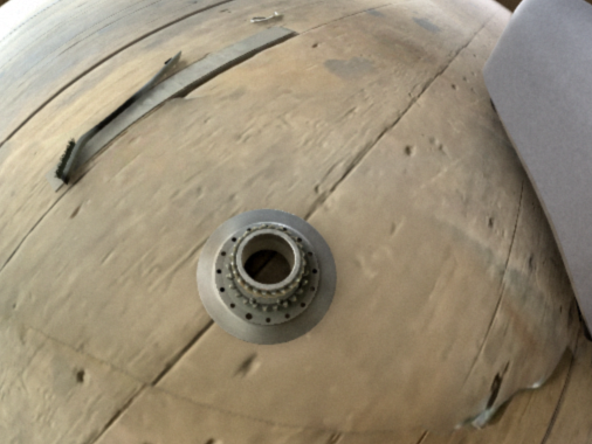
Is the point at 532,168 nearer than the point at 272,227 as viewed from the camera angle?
No

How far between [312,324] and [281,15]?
476mm

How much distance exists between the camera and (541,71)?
164 millimetres

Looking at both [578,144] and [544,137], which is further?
[544,137]

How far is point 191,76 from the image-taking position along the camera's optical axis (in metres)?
0.286

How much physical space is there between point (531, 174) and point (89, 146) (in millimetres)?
480

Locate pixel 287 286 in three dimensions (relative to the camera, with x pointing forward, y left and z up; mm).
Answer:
(167, 6, -41)

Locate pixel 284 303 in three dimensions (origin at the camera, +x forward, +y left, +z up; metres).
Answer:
(0.184, 0.008, -0.057)

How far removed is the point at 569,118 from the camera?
0.479ft

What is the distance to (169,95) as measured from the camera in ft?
0.884

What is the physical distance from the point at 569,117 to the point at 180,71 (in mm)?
437

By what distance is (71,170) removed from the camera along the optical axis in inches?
8.24

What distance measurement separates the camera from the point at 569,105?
14.2 cm

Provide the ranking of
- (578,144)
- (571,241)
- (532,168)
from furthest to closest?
(532,168) > (571,241) > (578,144)

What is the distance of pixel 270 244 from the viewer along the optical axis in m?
0.199

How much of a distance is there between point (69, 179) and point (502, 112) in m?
0.488

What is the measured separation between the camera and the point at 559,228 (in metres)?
0.180
